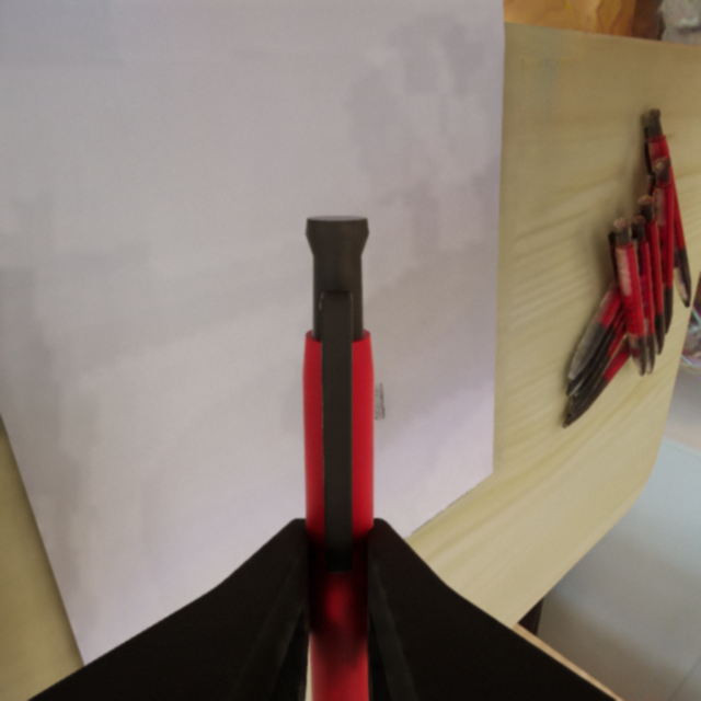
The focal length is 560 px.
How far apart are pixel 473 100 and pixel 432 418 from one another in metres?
0.139

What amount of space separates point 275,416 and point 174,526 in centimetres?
4.9

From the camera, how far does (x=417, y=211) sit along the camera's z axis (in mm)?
220

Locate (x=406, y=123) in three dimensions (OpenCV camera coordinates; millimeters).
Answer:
(20, -82, 203)

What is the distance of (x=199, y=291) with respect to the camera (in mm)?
167

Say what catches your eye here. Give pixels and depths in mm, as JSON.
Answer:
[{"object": "red pen", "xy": [332, 641], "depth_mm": 90}]

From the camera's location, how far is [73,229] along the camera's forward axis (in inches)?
5.46

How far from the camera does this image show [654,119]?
32.4 cm

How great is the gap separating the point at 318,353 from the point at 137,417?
0.108 m

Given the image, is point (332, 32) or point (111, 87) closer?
point (111, 87)

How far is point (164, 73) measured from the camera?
0.142 m

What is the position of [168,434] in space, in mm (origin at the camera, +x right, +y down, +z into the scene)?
(-56, 26, 174)

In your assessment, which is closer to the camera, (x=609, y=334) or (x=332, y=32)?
(x=332, y=32)

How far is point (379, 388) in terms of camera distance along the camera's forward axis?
8.96 inches

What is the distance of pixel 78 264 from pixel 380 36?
120mm

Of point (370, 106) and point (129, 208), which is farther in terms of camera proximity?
point (370, 106)

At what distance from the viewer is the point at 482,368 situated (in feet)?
0.934

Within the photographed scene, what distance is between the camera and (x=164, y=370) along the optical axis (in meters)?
0.167
